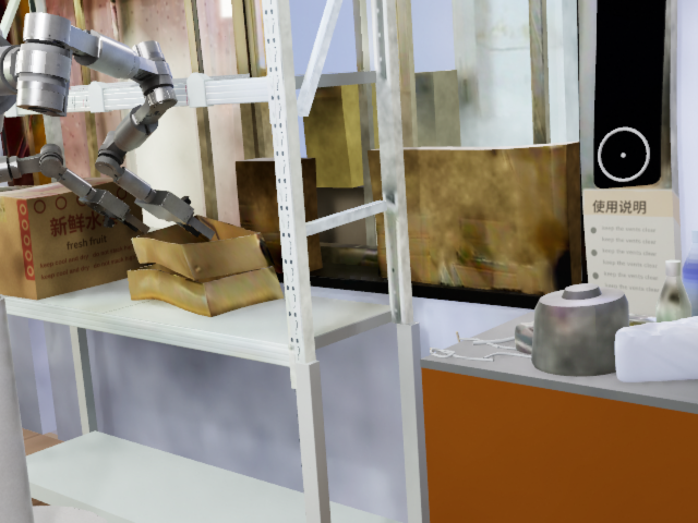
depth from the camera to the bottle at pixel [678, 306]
1.96m

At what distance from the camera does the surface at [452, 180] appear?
2.47m

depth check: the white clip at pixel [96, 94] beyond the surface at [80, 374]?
no

